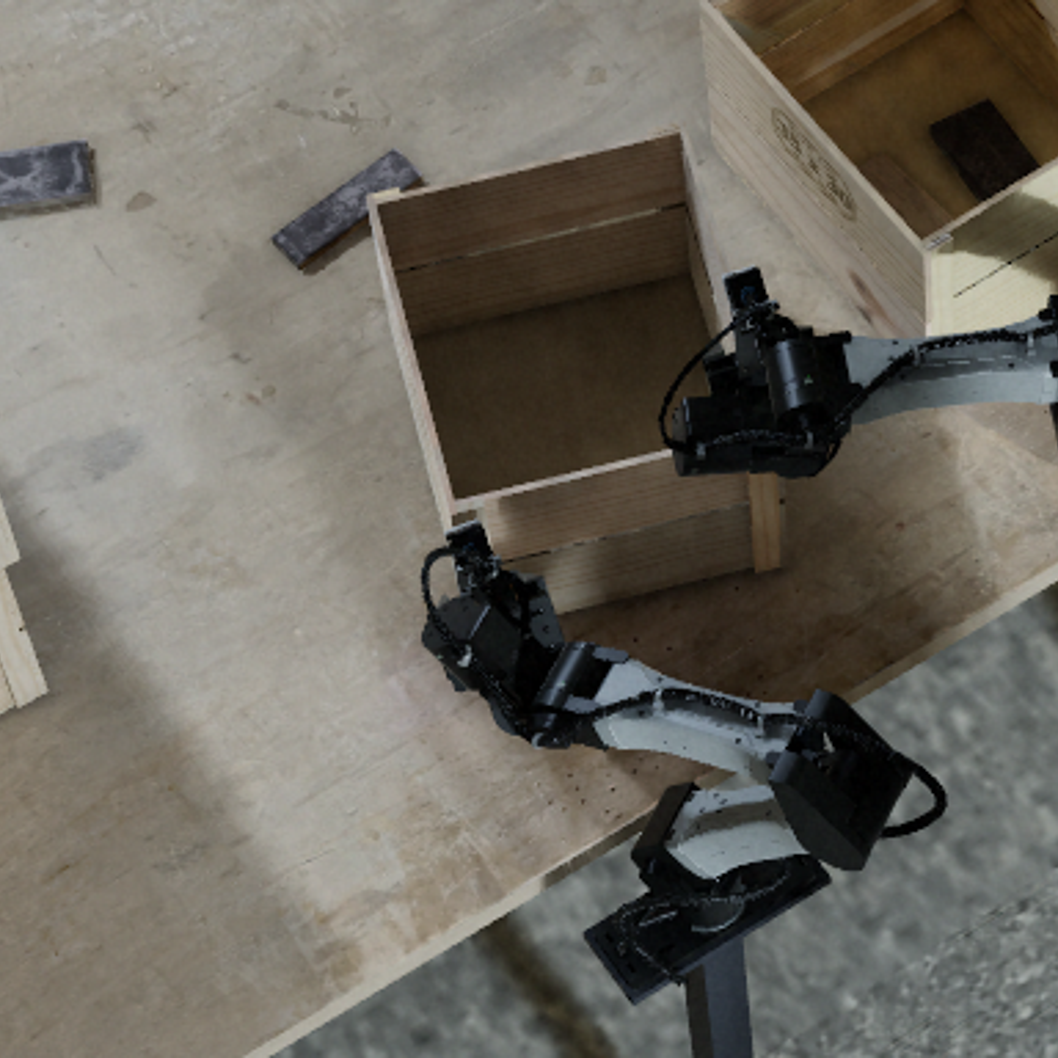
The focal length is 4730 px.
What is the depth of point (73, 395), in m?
4.49
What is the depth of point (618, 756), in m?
4.25
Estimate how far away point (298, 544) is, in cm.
438.4
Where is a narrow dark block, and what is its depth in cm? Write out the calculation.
Pixel: (376, 177)
Edge pixels: (283, 255), (411, 162)
Span in pixels = sqrt((411 - 283)**2 + (255 - 162)**2) = 158 px
Actual span ~ 15.7 cm
Depth = focal length * actual span / span in pixels = 4730 * 15.7 / 158 = 470.0 cm
